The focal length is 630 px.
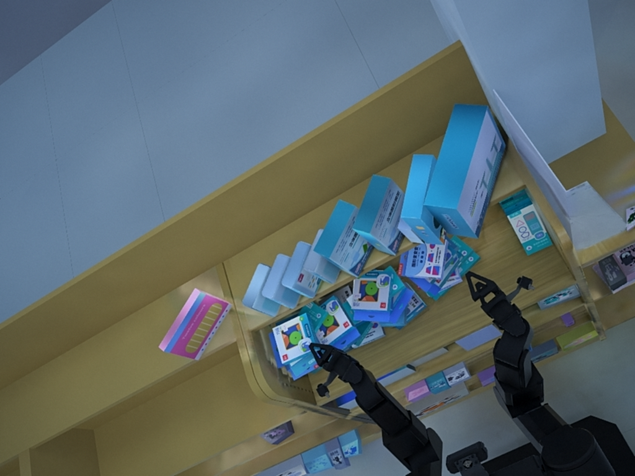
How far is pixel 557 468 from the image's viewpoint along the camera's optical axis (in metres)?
1.33

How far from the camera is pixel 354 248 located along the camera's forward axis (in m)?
1.73

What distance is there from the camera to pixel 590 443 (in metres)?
1.33

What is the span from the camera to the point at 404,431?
68.77 inches

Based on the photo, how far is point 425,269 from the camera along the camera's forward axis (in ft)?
6.01

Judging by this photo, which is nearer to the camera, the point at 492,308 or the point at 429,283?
the point at 492,308

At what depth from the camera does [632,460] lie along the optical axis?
223.8 cm

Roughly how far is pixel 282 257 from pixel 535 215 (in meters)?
0.74

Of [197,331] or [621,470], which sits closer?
[197,331]

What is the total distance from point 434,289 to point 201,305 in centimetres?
69.7

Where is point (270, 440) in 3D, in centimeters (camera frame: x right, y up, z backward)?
(-17.4, -75.5, -235.0)

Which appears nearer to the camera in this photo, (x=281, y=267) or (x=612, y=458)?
(x=281, y=267)

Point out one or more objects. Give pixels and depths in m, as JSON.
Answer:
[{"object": "blue puzzle box", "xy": [291, 351], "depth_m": 1.870}, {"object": "pink box", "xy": [179, 338], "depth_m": 1.845}]

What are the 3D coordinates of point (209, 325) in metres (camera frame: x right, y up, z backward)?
(-0.327, -0.265, -1.925)

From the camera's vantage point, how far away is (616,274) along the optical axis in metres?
2.00

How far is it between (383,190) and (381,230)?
4.21 inches

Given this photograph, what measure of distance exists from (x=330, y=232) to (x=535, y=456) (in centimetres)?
71.8

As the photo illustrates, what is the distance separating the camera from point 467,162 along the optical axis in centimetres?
151.5
